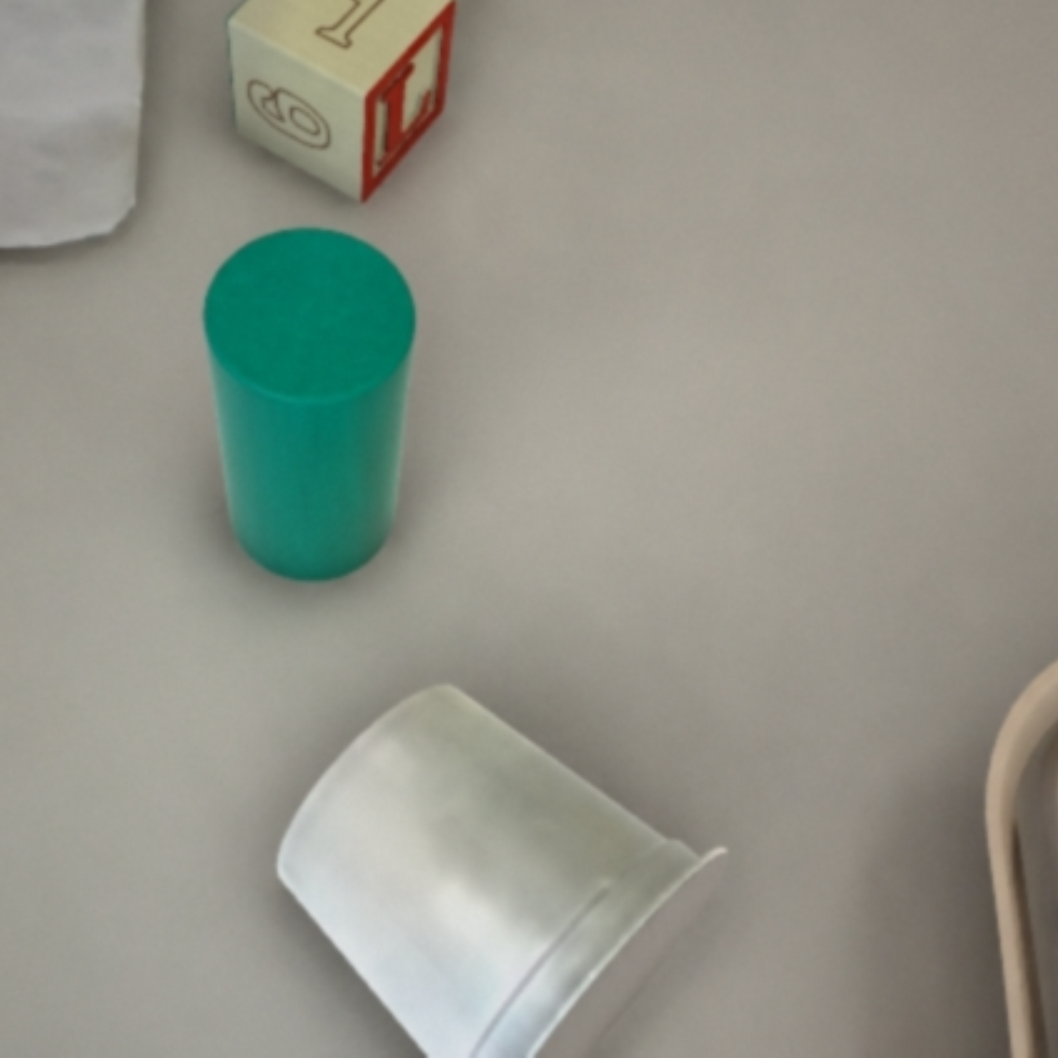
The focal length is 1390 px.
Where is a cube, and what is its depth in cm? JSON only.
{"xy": [313, 81], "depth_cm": 24.6}
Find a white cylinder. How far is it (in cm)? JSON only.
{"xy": [433, 794], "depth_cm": 17.9}
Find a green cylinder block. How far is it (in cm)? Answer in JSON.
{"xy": [321, 493], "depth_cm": 20.3}
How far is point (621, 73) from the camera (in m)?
0.292
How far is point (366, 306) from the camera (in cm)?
18.7
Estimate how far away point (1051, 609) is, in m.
0.248
